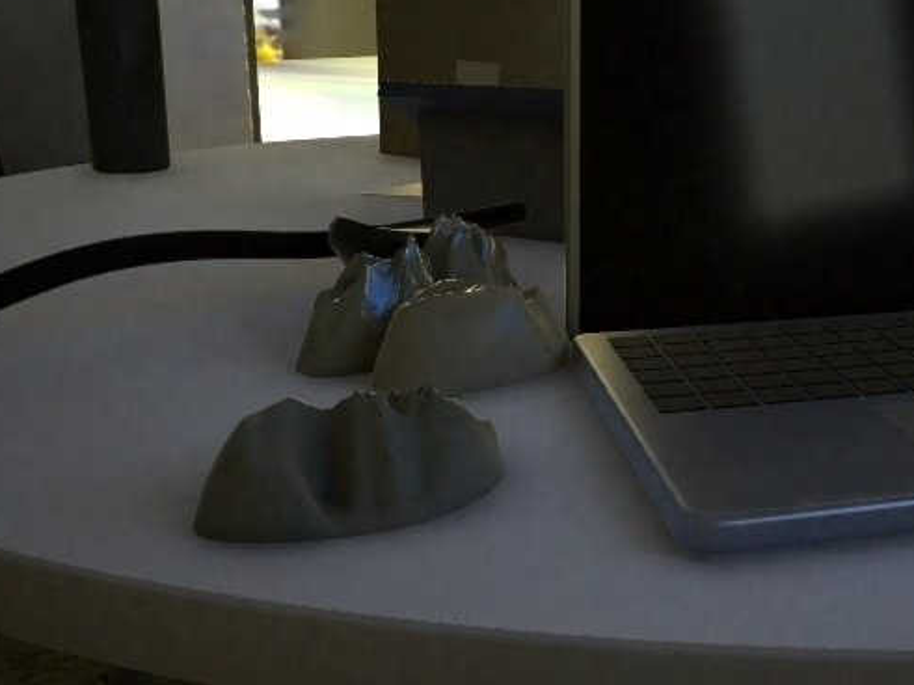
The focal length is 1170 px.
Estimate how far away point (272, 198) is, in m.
1.020
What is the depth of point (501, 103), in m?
0.798
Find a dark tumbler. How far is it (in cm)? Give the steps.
Pixel: (134, 99)
Endpoints: (80, 62), (163, 56)
Size in pixels = √((163 - 80)² + (62 - 56)²) = 83 px
Physical size ≈ 7.9 cm
Depth = focal length × physical size / size in pixels = 1170 × 7.9 / 83 = 111.4 cm
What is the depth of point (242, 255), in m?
0.589
